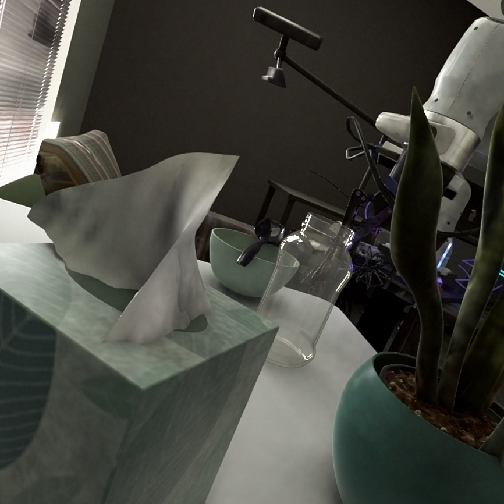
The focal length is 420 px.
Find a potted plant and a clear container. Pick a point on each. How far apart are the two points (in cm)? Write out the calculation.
Potted plant: pixel (418, 449), depth ≈ 25.4 cm
Clear container: pixel (306, 265), depth ≈ 44.4 cm
Difference across the image ≈ 13.3 cm
Depth difference = 44.4 - 25.4 = 19.0 cm
Total distance = sqrt(difference across the image^2 + depth difference^2) = sqrt(13.3^2 + 19.0^2) = 23.2 cm
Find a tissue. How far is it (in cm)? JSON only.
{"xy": [121, 233], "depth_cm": 21.1}
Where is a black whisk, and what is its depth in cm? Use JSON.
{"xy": [371, 268], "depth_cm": 66.2}
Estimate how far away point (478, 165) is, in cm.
106.0
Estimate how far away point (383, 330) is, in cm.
110.8
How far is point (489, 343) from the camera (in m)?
0.310
